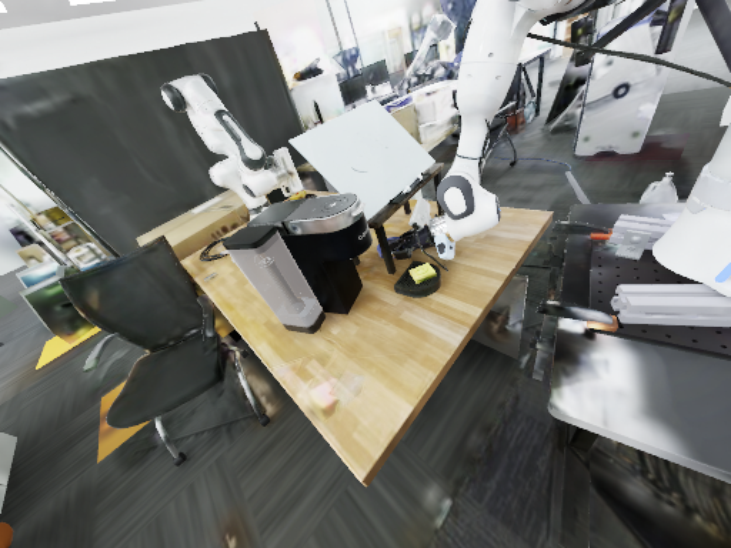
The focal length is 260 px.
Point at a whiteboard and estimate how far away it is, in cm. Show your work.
Pixel: (373, 164)
Edges: (331, 120), (408, 196)
Size in the image = √((408 − 331)² + (196 − 120)²) = 108 px
Actual size ≈ 32.5 cm
Distance from the camera = focal length × actual size / size in the image = 260 × 32.5 / 108 = 78.2 cm
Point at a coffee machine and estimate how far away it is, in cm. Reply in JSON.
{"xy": [314, 234], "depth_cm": 56.0}
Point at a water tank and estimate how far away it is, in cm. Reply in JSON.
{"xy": [284, 278], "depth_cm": 59.9}
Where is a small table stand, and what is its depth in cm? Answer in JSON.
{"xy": [386, 210], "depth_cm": 72.4}
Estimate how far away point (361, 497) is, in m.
1.00
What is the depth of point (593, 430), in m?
0.34
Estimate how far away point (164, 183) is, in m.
1.87
